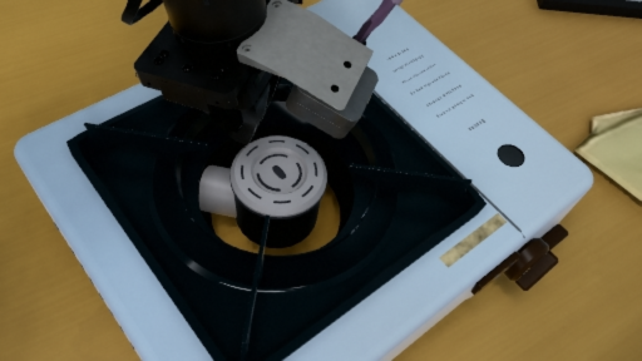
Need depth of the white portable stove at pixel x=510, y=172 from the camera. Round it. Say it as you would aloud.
Forty-four centimetres.
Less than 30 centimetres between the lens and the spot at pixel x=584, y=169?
No.
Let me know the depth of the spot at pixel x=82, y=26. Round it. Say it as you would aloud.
Fifty-nine centimetres.
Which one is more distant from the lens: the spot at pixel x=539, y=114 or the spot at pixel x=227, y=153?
The spot at pixel x=539, y=114.
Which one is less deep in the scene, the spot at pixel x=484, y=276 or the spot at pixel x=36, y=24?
The spot at pixel x=484, y=276.
